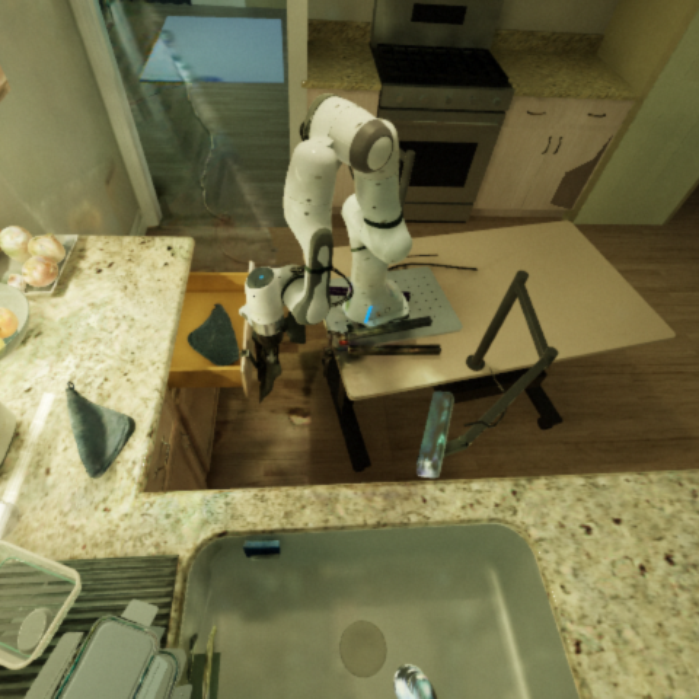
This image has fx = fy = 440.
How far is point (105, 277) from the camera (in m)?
1.376
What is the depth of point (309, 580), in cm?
110.3
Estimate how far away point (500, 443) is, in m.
2.122
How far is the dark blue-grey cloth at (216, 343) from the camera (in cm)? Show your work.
Actual span: about 14.7 cm
Endpoints: (204, 358), (232, 324)
Span in pixels = sqrt((232 - 204)^2 + (358 - 324)^2) = 44 px
Depth = focal length * actual span / span in pixels = 440 * 14.7 / 44 = 147.0 cm
